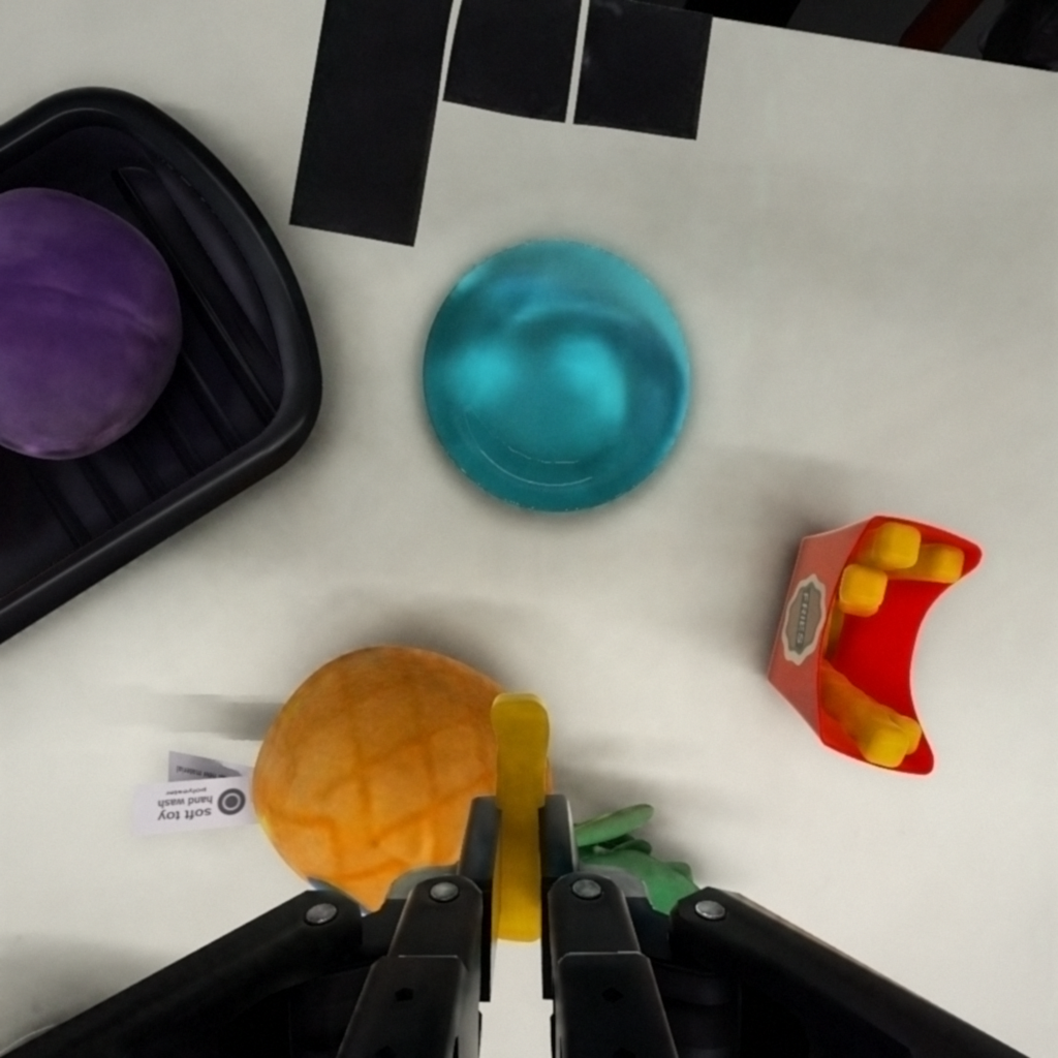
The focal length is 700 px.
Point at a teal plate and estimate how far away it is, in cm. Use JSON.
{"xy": [572, 349], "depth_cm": 27.6}
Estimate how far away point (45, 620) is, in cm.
27.5
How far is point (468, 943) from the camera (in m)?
0.099
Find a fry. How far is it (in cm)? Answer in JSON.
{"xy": [848, 713], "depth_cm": 22.1}
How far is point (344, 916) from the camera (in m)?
0.105
